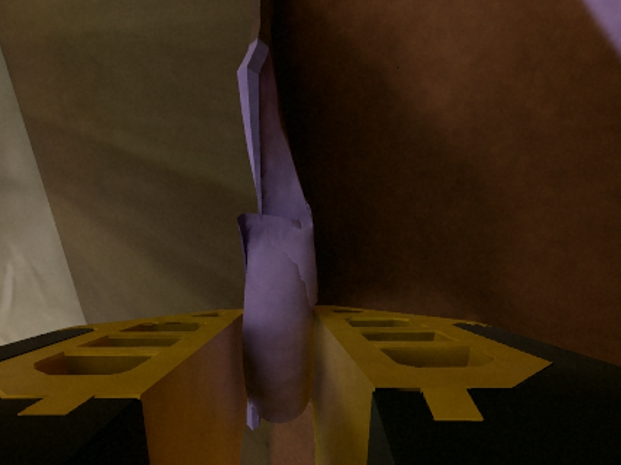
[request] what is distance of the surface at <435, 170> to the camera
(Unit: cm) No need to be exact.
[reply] 10 cm
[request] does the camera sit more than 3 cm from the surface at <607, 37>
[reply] yes
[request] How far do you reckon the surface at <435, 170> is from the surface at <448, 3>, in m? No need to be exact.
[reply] 0.04 m
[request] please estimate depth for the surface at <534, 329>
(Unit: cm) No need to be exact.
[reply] 10 cm
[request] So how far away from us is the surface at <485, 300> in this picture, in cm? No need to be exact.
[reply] 11 cm
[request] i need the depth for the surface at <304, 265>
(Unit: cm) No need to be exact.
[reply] 8 cm
